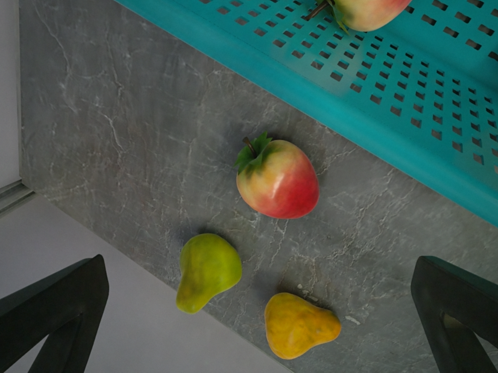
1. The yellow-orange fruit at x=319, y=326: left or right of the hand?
It's right for the yellow-orange fruit at x=319, y=326.
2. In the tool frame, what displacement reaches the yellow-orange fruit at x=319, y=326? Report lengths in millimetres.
You'd move 73 millimetres right, 218 millimetres down and 162 millimetres forward.
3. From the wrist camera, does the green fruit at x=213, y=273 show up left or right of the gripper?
Left, no doubt.
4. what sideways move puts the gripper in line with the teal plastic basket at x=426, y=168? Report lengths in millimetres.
Around 73 millimetres right.
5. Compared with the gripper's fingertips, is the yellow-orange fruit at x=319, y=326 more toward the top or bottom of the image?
The yellow-orange fruit at x=319, y=326 is nearer the bottom of the image than the gripper's fingertips.
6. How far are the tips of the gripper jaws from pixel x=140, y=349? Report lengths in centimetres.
Pixel x=140, y=349 is 44 centimetres away.
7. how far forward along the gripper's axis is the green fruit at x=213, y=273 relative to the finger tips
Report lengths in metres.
0.18 metres.
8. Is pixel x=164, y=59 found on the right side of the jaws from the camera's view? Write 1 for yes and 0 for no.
0
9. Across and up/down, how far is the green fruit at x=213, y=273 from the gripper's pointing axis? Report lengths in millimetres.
The sideways and vertical offset from the gripper's axis to the green fruit at x=213, y=273 is 39 millimetres left and 165 millimetres down.
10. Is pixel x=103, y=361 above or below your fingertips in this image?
In the image, pixel x=103, y=361 is below the fingertips.
